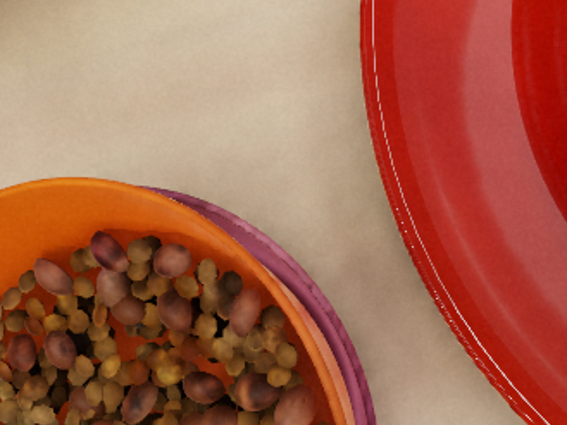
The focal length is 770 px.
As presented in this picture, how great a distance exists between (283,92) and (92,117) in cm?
5.9

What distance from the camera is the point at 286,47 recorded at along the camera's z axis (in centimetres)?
21.6

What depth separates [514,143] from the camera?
0.595 feet

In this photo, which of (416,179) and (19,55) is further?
(19,55)

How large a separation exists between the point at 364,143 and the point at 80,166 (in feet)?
0.282

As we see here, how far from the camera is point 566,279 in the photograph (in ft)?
0.578

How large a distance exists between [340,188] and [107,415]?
82 mm

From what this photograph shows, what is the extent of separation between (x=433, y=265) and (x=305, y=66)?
7.0 cm

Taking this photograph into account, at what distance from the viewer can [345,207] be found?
0.210m

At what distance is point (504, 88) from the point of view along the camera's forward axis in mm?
183

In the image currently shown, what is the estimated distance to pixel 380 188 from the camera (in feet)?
0.679

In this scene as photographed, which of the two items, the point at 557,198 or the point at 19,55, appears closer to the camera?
the point at 557,198

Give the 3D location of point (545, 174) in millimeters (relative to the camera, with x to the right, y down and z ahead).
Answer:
(62, -9, 181)

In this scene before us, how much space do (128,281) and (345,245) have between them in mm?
61

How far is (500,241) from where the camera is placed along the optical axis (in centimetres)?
17.8

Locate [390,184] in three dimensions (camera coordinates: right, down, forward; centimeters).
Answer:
(2.5, -0.7, 18.0)

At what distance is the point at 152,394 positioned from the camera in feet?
0.584

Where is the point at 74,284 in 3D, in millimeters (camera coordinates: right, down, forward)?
(-48, 16, 181)

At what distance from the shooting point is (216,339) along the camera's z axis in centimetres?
17.1

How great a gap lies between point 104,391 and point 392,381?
73 millimetres
